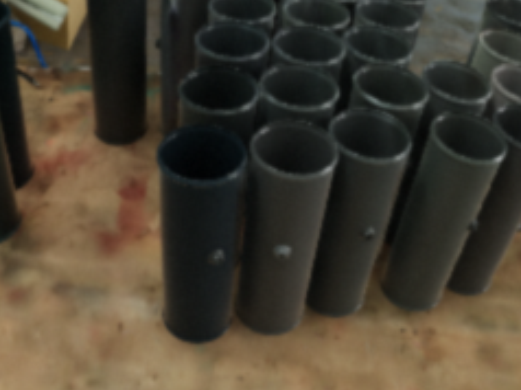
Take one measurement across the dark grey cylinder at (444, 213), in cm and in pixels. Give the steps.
Actual size: about 8.8 cm
Endpoints: (407, 199), (476, 226)
Size in the image = sqrt((476 - 407)^2 + (226 - 199)^2) = 74 px
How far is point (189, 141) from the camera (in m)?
0.694
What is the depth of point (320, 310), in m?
0.891
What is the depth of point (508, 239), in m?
0.884
